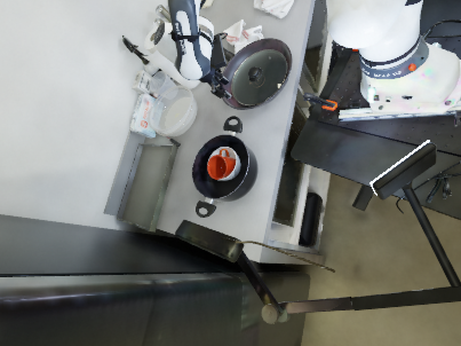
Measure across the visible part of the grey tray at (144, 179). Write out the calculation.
Real span ≈ 42.2 cm
Edges: (135, 226), (157, 144)
Span in pixels = √((157 - 135)² + (226 - 144)²) = 85 px
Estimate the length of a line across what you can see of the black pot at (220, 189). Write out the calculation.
Real span ≈ 25.7 cm
Edges: (205, 143), (237, 200)
Span in pixels = √((237 - 205)² + (200 - 143)²) = 65 px
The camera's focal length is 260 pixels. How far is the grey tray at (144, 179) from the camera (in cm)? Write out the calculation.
Distance = focal length · real span / span in pixels = 260 · 42.2 / 85 = 129.1 cm
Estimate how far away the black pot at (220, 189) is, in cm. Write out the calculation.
Distance = focal length · real span / span in pixels = 260 · 25.7 / 65 = 102.8 cm
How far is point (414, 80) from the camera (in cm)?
59.8
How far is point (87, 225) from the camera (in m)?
1.240
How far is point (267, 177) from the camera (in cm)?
94.3
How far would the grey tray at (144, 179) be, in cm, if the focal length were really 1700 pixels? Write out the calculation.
Distance = focal length · real span / span in pixels = 1700 · 42.2 / 85 = 844.0 cm
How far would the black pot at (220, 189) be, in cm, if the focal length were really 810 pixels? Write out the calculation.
Distance = focal length · real span / span in pixels = 810 · 25.7 / 65 = 320.3 cm
